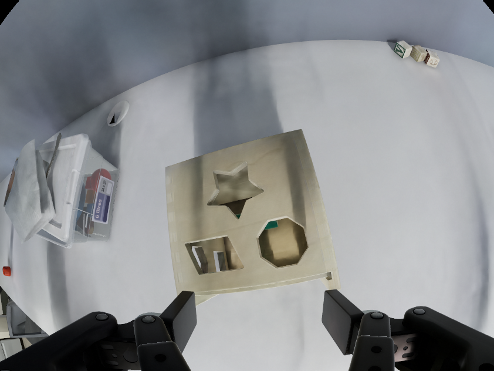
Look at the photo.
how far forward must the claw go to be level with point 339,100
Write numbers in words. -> Eight inches
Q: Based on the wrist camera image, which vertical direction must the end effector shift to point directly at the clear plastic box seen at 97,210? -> Up
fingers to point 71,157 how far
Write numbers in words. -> Seventeen inches
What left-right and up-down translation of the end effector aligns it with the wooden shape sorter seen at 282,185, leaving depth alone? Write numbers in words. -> Right: one inch, then up: three inches
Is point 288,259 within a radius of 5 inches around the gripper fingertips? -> No
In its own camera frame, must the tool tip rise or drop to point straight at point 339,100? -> Up
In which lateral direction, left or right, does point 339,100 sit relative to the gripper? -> Right
